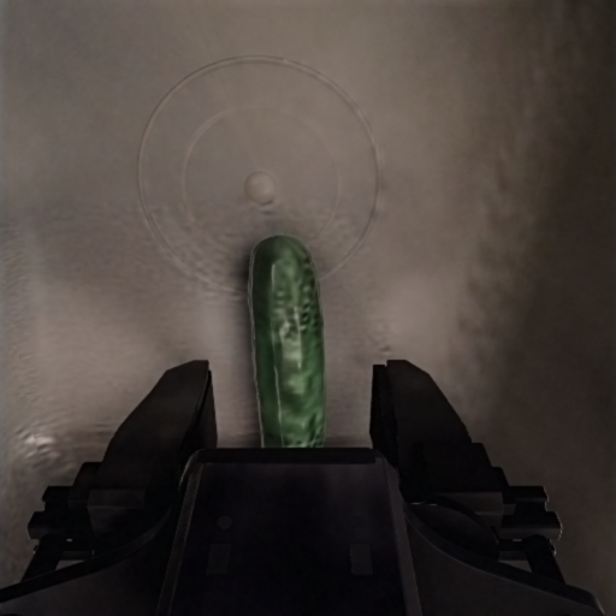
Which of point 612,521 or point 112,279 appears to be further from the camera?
point 112,279

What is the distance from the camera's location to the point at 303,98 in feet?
0.445

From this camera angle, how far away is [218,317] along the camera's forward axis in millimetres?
163

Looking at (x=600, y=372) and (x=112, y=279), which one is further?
(x=112, y=279)

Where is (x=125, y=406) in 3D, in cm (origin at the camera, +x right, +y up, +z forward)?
(-5.5, -2.9, 17.7)

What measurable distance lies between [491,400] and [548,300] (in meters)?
0.038

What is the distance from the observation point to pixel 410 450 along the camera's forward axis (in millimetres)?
117

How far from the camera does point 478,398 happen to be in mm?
172

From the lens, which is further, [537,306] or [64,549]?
[537,306]

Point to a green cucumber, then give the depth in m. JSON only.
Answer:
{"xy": [279, 355], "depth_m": 0.147}

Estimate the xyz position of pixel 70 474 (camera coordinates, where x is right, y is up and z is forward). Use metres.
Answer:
(-0.075, -0.053, 0.187)

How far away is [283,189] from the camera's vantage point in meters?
0.146

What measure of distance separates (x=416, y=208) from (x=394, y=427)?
56 millimetres

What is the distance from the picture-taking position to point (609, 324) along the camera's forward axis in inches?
4.82

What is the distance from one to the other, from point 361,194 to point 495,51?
1.71 inches

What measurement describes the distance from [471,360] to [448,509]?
7.9 cm

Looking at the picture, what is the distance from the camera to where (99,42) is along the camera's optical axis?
0.424 ft

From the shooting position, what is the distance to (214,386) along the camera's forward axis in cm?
17.5
